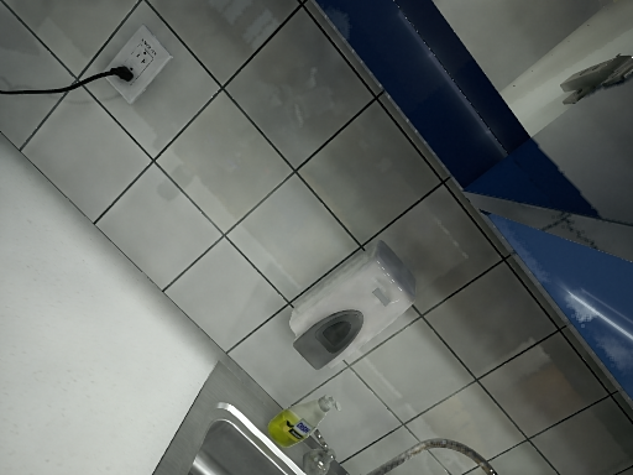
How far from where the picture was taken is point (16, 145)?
2.352 ft

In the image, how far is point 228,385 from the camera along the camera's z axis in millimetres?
748

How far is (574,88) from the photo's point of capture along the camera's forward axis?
13.69 inches

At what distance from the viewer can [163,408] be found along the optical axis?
1.968 feet

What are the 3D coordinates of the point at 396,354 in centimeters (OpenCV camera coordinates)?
(17.7, 25.9, 78.0)

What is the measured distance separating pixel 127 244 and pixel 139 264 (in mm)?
48

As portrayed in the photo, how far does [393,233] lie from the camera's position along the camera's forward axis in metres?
0.705

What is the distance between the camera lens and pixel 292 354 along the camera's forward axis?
0.802m

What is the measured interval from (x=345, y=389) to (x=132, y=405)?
0.449 meters

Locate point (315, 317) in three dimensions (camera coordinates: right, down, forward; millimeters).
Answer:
(-1, 151, 666)

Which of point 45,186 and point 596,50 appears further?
point 45,186

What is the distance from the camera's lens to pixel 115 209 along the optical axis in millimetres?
737

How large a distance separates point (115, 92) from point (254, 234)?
1.237ft

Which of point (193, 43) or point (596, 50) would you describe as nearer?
point (596, 50)

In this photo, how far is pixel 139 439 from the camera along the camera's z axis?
534 millimetres

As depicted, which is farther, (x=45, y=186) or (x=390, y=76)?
(x=45, y=186)

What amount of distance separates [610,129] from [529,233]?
144mm
